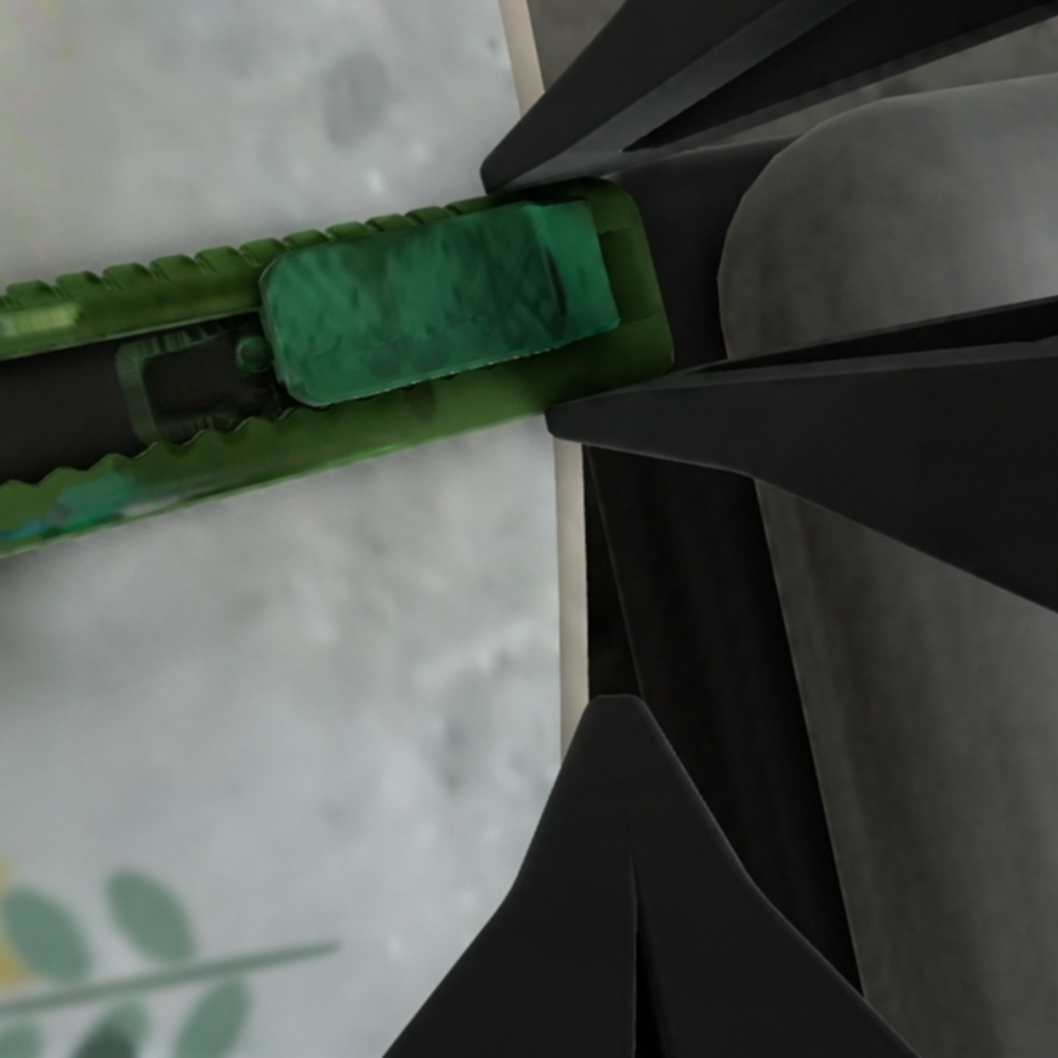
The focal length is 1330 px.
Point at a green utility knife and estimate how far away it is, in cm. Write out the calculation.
Location: (481, 331)
Edge pixels: (172, 255), (236, 494)
Size in the image = √((236 − 172)² + (494 − 255)²) = 247 px
True size ≈ 2.3 cm
Depth = focal length × true size / size in the image = 1330 × 2.3 / 247 = 12.4 cm
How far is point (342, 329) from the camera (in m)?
0.13
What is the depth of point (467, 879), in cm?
16.2
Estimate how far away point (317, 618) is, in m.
0.16
